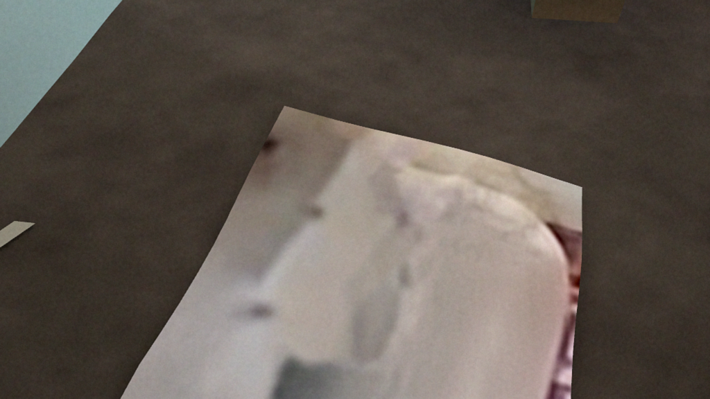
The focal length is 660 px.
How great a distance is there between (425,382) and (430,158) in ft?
0.419

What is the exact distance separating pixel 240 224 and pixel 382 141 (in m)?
0.093

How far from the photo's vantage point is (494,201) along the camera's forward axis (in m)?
0.347

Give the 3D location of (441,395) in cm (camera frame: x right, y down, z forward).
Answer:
(3.8, 8.6, 29.0)

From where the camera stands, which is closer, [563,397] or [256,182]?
[563,397]

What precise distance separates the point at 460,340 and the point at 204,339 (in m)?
0.119

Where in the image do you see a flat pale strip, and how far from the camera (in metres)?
(7,233), 0.358 metres

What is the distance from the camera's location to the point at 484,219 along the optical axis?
34.0cm

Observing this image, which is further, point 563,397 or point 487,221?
point 487,221

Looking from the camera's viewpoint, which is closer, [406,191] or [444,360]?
[444,360]

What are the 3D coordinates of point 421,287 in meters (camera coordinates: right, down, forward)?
(0.032, 0.043, 0.318)

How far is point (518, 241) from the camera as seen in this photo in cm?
33.2

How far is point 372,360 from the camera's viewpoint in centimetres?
29.8

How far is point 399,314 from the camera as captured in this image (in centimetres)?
31.1

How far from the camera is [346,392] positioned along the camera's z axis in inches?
11.44

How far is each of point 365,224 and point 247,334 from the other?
0.082m

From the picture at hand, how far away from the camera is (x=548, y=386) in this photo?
0.953 feet

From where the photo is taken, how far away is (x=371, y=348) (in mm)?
302
